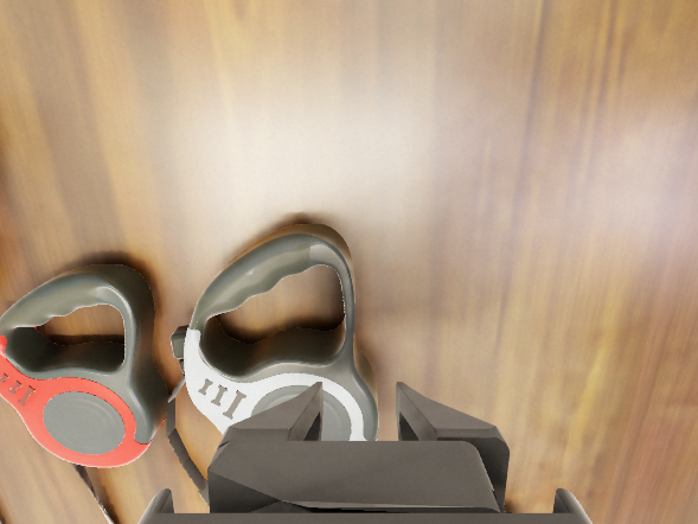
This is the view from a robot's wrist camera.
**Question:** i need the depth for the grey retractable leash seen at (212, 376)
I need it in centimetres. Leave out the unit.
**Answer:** 22.4

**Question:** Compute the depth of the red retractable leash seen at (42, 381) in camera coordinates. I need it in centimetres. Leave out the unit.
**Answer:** 23.3

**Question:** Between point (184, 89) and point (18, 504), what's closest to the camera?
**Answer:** point (184, 89)

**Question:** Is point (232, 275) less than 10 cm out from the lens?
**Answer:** no

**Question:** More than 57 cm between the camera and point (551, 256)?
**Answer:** no

